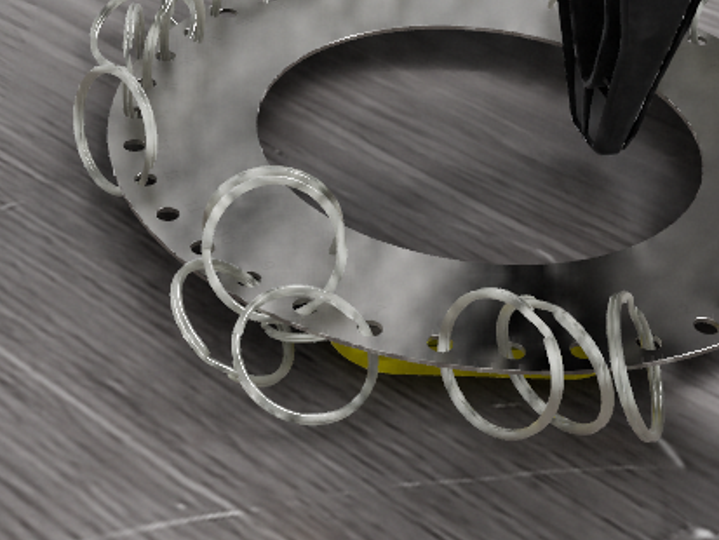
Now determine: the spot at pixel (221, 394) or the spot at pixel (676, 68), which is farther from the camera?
the spot at pixel (676, 68)
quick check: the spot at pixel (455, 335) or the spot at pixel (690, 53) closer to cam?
the spot at pixel (455, 335)
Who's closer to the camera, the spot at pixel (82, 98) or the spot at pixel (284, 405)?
the spot at pixel (284, 405)
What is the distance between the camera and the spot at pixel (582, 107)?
approx. 30.2 centimeters
